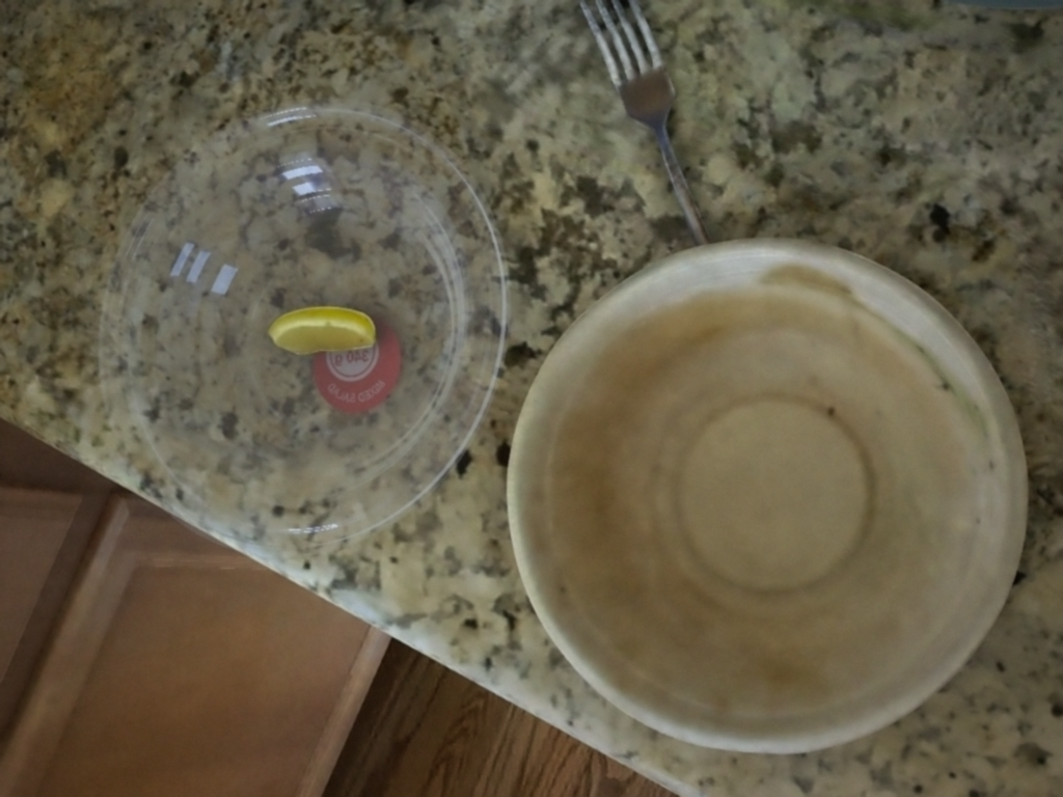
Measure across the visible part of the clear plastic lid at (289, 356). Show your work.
Actual size ≈ 22.7 cm
Edges: (200, 535), (408, 119)
Size in pixels = √((408 − 200)² + (535 − 119)²) = 465 px
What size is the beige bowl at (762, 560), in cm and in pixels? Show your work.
Actual size ≈ 20.6 cm
Edges: (562, 654), (972, 338)
Size in pixels = √((972 − 562)² + (654 − 338)²) = 518 px
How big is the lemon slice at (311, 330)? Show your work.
Actual size ≈ 5.5 cm
Edges: (270, 335), (373, 324)
Size in pixels = √((373 − 270)² + (335 − 324)²) = 104 px
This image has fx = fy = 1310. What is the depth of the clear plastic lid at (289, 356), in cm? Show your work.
Depth = focal length × actual size / size in pixels = 1310 × 22.7 / 465 = 64.0 cm
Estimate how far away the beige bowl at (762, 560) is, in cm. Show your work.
Depth = focal length × actual size / size in pixels = 1310 × 20.6 / 518 = 52.1 cm
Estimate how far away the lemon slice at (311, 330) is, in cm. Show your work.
Depth = focal length × actual size / size in pixels = 1310 × 5.5 / 104 = 69.3 cm
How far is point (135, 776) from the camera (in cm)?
114.7
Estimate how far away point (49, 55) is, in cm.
76.0
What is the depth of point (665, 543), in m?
0.592
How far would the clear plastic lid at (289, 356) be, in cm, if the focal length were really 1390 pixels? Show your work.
Depth = focal length × actual size / size in pixels = 1390 × 22.7 / 465 = 67.9 cm
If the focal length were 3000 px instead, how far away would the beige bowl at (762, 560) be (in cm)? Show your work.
Depth = focal length × actual size / size in pixels = 3000 × 20.6 / 518 = 119.3 cm
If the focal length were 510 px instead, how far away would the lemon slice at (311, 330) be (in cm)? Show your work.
Depth = focal length × actual size / size in pixels = 510 × 5.5 / 104 = 27.0 cm
